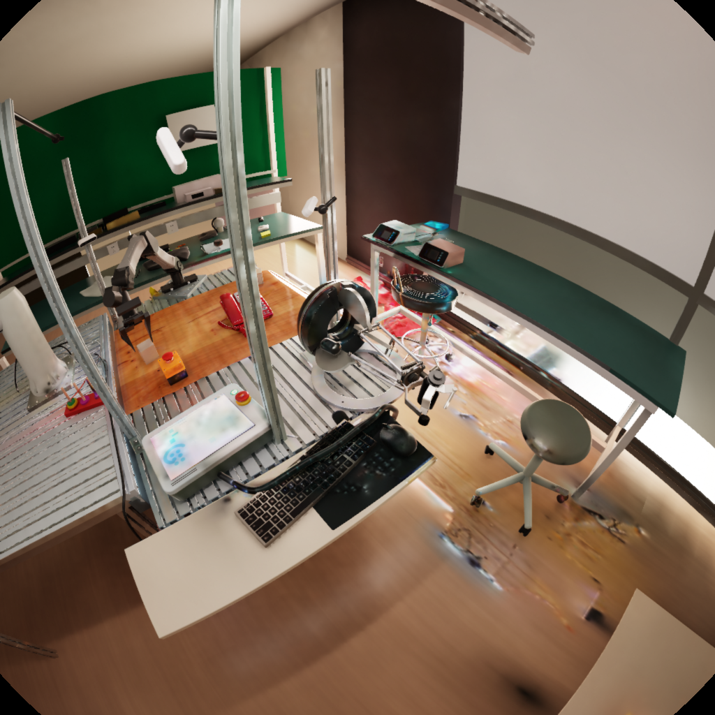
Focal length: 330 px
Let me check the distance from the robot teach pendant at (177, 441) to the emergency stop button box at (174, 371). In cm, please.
29.5
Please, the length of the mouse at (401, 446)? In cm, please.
9.7
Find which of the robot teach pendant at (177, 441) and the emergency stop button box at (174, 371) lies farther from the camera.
emergency stop button box
